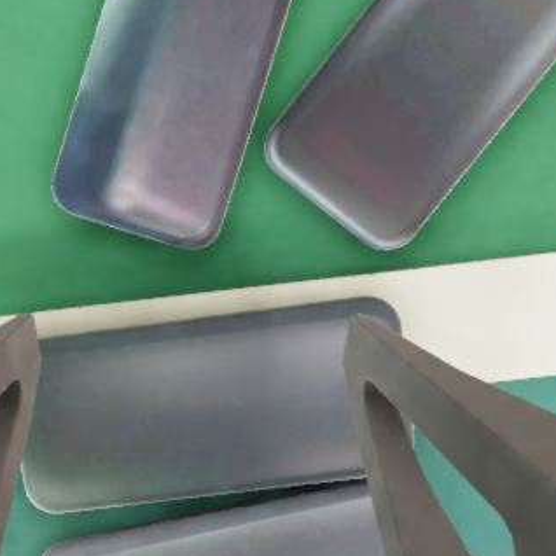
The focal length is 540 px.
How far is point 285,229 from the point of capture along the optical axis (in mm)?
172

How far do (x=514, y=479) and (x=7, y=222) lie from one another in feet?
0.493

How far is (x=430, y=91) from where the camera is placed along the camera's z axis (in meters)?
0.169

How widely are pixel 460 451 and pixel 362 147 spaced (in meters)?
0.107

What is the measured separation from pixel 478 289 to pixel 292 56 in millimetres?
91

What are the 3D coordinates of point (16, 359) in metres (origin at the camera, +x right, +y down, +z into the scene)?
(-0.052, 0.016, 0.101)

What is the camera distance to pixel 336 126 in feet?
0.544

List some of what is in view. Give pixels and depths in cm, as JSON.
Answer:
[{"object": "dark rounded slab", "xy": [161, 139], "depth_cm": 15.8}]

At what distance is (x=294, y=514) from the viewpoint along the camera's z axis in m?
0.168

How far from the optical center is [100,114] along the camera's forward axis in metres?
0.156

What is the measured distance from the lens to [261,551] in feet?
0.547

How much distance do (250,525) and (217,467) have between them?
2.0 cm

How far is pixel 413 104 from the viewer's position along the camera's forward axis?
0.168 metres

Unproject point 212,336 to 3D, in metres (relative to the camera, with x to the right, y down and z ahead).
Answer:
(-0.020, 0.017, 0.159)

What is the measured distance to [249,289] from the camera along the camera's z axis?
0.167 m
